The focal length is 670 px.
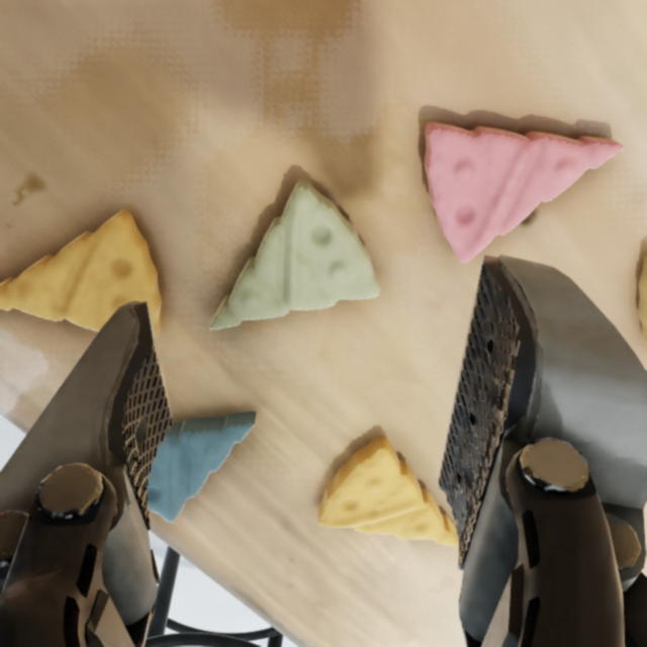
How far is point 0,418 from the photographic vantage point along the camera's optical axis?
26.53 inches

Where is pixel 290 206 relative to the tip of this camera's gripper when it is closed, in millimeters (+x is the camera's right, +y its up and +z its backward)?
(-6, 28, -43)

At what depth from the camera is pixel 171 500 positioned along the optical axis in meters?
0.219

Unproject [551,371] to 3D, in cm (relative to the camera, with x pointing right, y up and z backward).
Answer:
(2.9, -0.6, -8.6)

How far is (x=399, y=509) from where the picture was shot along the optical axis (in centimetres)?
22.1

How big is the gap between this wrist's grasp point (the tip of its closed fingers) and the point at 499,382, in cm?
4.6

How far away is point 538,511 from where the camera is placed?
0.076 metres

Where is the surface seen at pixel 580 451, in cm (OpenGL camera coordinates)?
(3.4, -1.7, -8.8)

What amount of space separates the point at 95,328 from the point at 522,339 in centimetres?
13.8

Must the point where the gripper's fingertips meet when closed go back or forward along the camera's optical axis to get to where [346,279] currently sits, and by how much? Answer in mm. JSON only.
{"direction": "forward", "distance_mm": 52}

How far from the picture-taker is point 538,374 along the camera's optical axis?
0.283 feet

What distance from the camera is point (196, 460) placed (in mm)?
214

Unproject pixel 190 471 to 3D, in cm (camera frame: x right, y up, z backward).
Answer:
(-4.2, -4.7, -21.5)

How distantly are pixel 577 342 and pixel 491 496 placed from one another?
0.077 feet

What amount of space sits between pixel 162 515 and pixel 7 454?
554 mm

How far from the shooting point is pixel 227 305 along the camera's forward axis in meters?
0.191

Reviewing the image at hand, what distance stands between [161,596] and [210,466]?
86.8cm

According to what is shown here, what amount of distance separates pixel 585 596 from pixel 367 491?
154mm

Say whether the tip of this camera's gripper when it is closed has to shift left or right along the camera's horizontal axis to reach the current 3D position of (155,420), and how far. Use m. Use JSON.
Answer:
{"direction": "left", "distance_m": 0.028}

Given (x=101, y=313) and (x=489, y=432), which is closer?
(x=489, y=432)

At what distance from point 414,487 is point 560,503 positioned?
148 millimetres

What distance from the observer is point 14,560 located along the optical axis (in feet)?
0.256

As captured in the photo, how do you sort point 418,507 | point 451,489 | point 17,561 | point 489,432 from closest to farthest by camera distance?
1. point 17,561
2. point 489,432
3. point 451,489
4. point 418,507

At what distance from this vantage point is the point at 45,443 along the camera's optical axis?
0.100m

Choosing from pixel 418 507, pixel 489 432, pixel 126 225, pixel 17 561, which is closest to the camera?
pixel 17 561

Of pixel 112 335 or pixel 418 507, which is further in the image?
pixel 418 507

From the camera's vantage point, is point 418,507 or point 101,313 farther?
point 418,507
